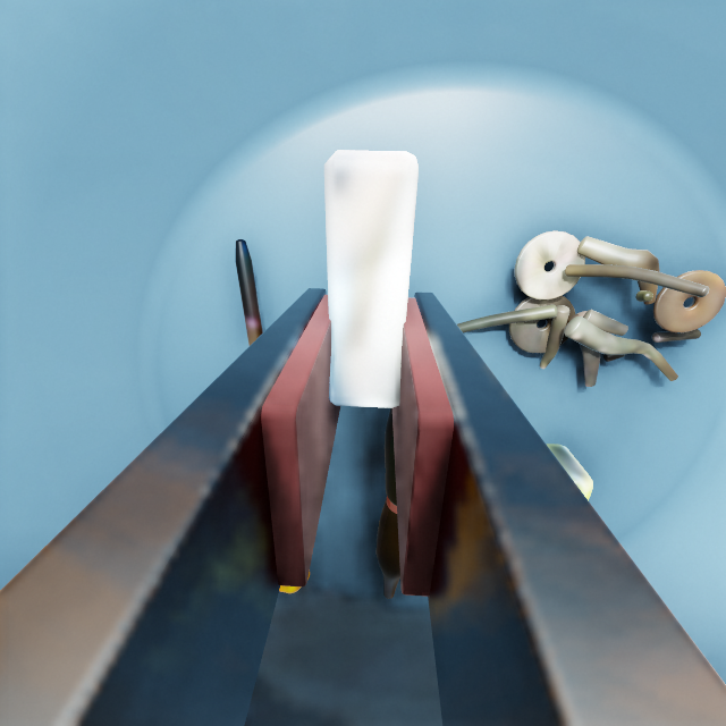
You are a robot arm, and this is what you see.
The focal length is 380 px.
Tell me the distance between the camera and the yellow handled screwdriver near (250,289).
115 mm

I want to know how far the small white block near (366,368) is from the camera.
56 mm

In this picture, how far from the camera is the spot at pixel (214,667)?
25 mm

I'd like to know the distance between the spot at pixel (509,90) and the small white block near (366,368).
88 mm

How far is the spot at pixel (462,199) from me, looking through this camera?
106 mm

